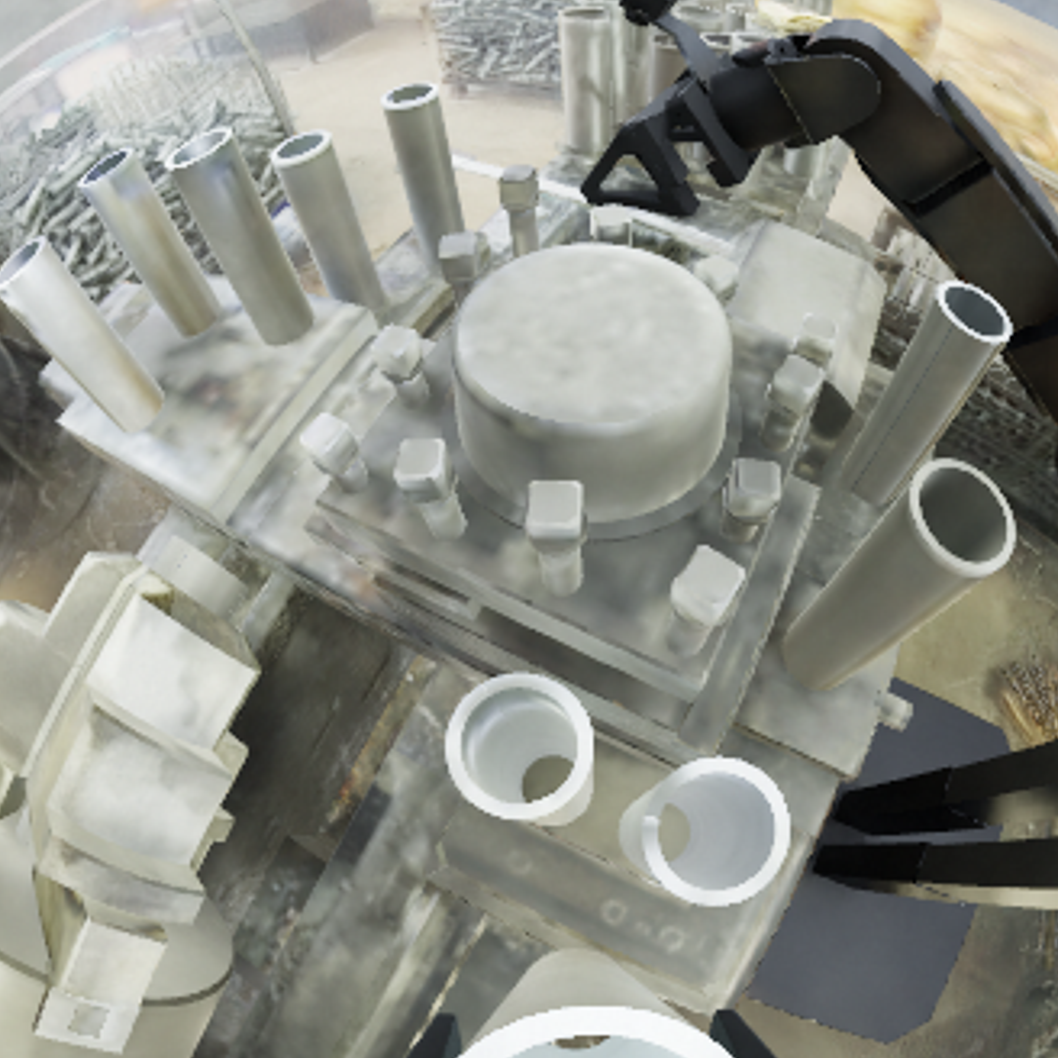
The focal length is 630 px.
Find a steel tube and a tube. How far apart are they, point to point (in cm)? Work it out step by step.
Steel tube: pixel (946, 501), depth ≈ 21.1 cm
Tube: pixel (517, 698), depth ≈ 20.1 cm
Difference across the image ≈ 17.9 cm
Depth difference = 21.1 - 20.1 = 1.0 cm
Total distance = √(difference across the image² + depth difference²) = √(17.9² + 1.0²) = 17.9 cm
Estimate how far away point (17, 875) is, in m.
0.167
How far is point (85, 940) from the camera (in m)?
0.135
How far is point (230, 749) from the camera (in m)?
0.273
